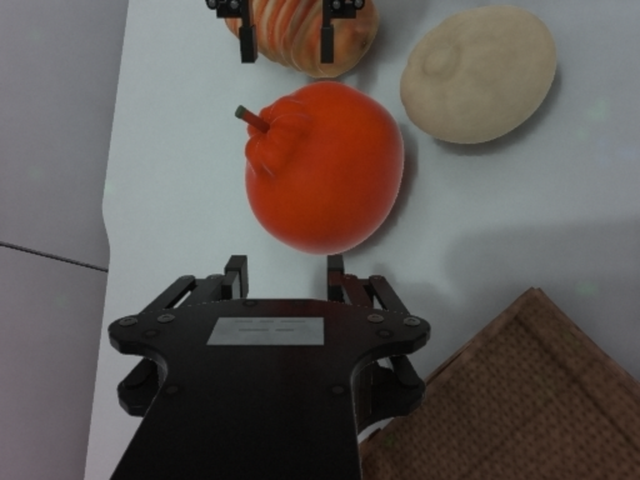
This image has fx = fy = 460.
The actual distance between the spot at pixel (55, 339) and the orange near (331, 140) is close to 30 cm.
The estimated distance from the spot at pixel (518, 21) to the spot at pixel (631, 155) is 7 cm.
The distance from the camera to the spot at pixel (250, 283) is 29 cm.
